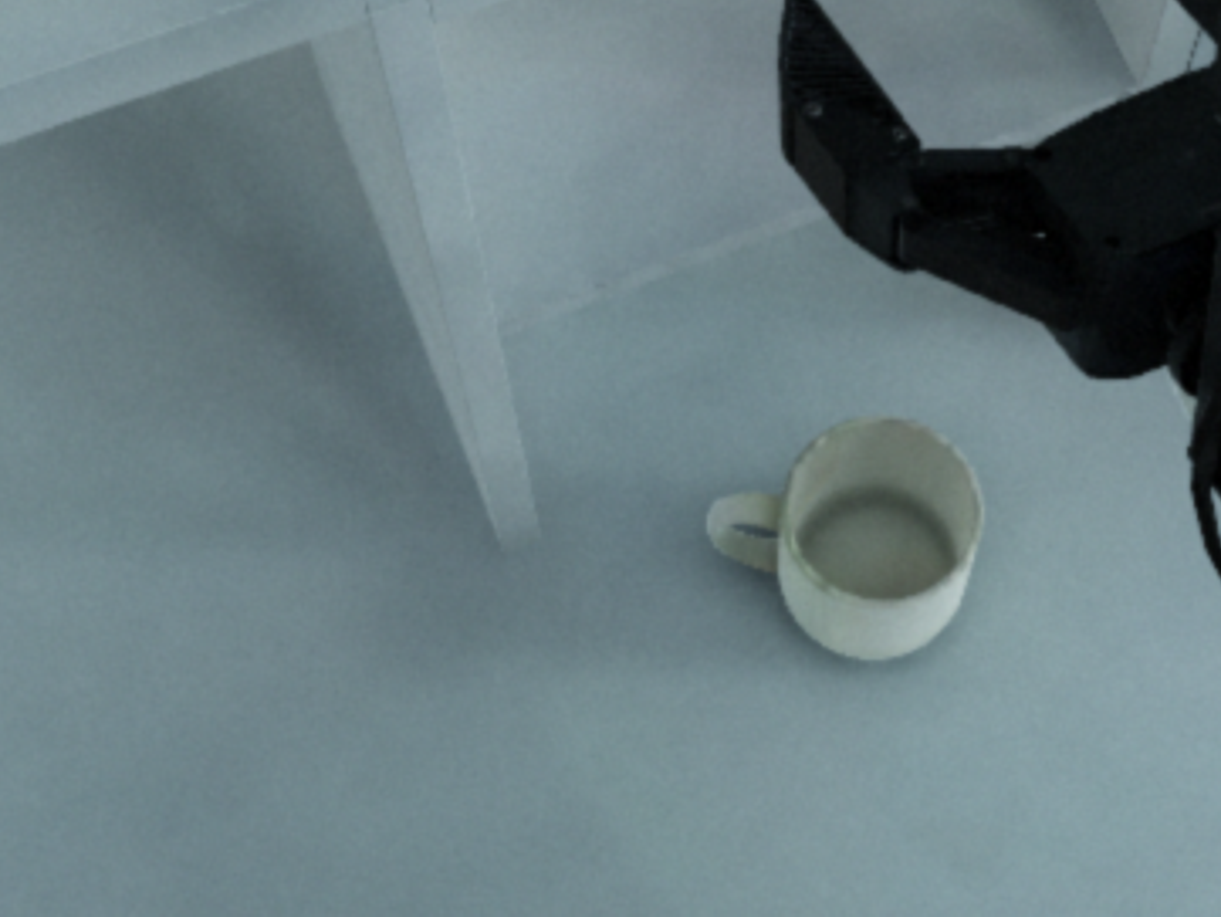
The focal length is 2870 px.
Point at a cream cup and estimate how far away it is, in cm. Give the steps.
Position in the image: (850, 488)
Opposite edges: (796, 456), (953, 613)
Size in the image = sqrt((953 - 796)^2 + (613 - 456)^2) = 222 px
Actual size: about 9.7 cm
Distance from the camera = focal length * actual size / size in the image = 2870 * 9.7 / 222 = 125.4 cm
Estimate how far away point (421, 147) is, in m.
0.867
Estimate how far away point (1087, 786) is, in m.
1.226
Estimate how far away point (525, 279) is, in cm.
102.5
